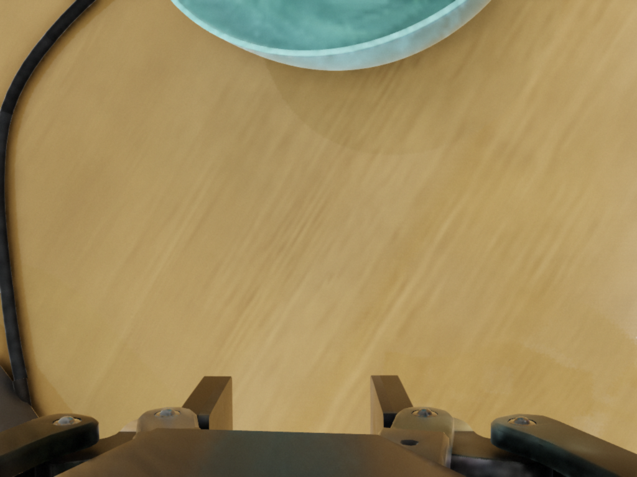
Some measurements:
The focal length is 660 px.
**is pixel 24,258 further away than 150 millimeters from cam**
Yep

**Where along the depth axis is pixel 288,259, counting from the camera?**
Around 299 millimeters

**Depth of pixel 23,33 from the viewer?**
Around 366 millimeters

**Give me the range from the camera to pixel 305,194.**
Around 301 millimeters

